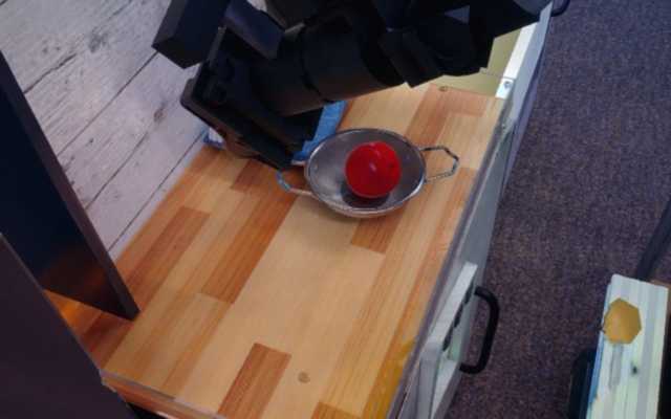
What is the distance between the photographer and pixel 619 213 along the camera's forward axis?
123.9cm

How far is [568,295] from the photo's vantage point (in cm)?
112.3

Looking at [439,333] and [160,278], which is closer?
[160,278]

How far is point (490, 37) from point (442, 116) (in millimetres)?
267

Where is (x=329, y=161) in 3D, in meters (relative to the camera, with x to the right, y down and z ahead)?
(-0.005, -0.041, 0.583)

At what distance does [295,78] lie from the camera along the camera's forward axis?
0.446 m

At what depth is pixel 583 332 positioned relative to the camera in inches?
42.35

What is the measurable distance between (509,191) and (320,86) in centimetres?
91.1

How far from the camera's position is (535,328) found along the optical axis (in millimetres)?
1084

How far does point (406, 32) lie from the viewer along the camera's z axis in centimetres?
37.2

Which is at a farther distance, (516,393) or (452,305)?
(516,393)

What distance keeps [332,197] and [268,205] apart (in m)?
0.054

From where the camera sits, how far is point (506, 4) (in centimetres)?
35.3

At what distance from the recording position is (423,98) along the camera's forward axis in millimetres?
654

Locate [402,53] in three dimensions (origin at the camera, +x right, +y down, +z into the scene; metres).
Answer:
(0.037, -0.087, 0.384)

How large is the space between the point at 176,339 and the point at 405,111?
30.1 cm

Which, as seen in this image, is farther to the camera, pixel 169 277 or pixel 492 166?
pixel 492 166
